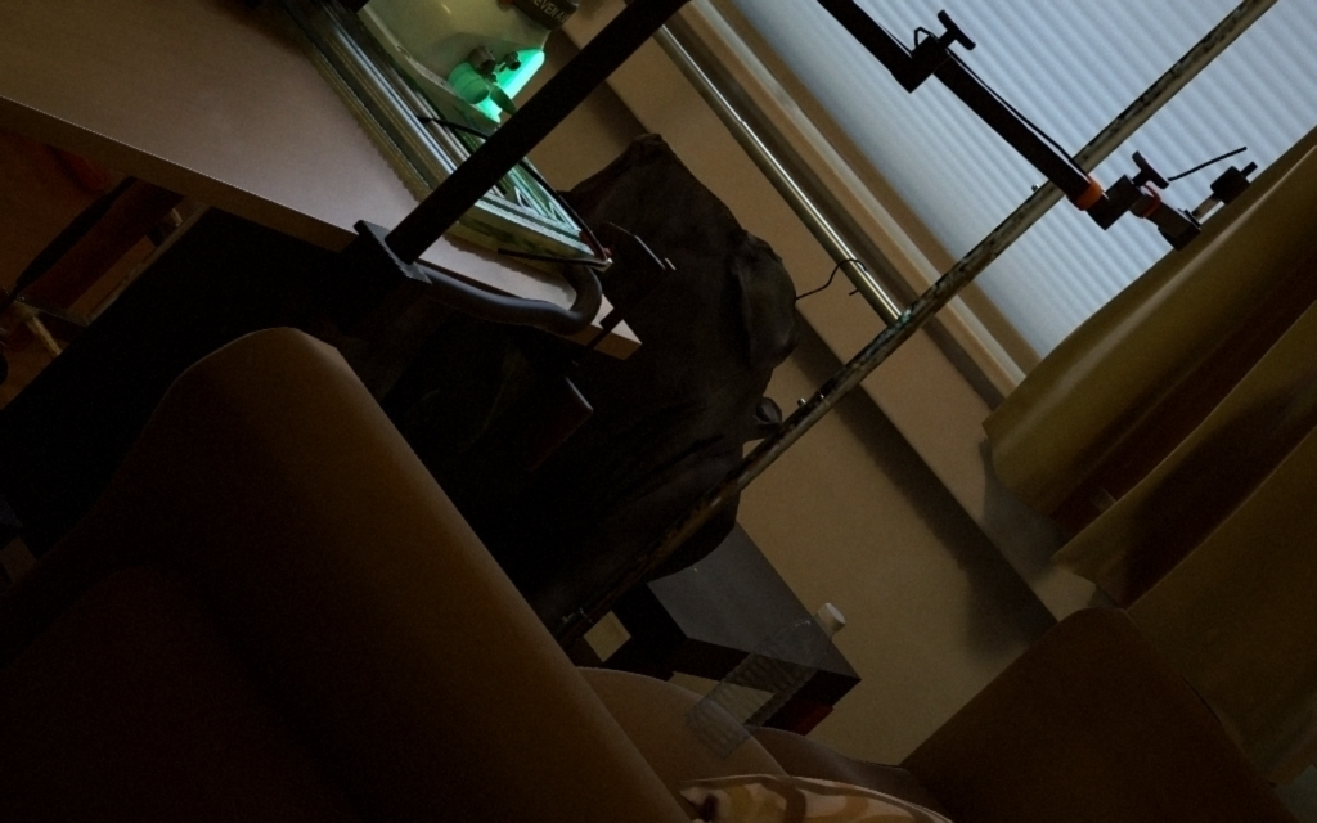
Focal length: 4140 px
Operator: how wide is the plastic water bottle at (x=776, y=661), more than 0.1 feet?
Robot: Yes
Operator: What is the depth value of the metal clothes rack at (x=832, y=388)? Roughly is fine.
Robot: 15 feet
